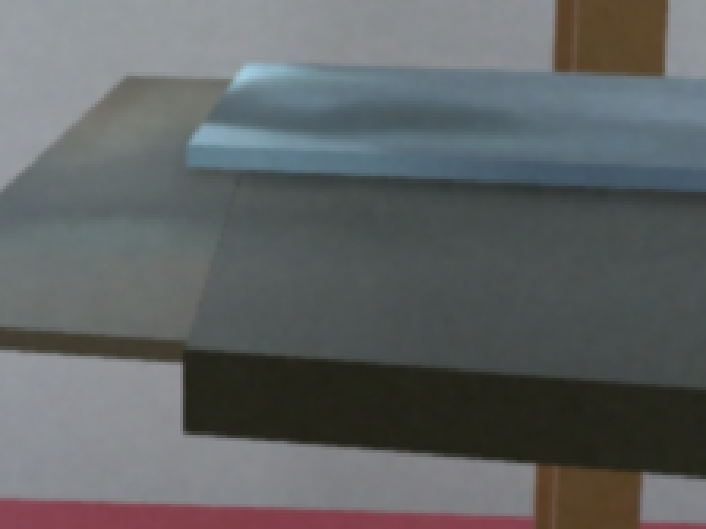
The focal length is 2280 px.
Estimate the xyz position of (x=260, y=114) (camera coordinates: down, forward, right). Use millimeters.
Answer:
(-50, 775, -31)

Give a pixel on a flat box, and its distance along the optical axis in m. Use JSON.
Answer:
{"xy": [417, 102], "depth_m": 0.817}

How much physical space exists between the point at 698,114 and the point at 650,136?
2.41 inches

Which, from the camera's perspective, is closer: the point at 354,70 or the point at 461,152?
the point at 461,152

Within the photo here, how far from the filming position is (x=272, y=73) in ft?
2.91

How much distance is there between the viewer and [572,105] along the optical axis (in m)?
0.82

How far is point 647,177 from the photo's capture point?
0.69m

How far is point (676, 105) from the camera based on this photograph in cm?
82.7

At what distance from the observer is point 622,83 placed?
886 millimetres

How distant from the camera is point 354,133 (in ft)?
2.42

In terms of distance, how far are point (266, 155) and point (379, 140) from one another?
4.2 centimetres

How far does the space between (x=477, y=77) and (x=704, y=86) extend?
3.47 inches

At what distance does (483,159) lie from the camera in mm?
696

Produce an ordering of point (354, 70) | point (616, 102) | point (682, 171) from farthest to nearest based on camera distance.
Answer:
point (354, 70)
point (616, 102)
point (682, 171)

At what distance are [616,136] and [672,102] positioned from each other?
0.10m

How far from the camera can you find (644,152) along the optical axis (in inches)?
28.16

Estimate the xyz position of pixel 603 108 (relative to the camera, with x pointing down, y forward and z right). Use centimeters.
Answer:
(-5.6, 81.4, 8.9)

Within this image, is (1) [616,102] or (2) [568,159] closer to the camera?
(2) [568,159]
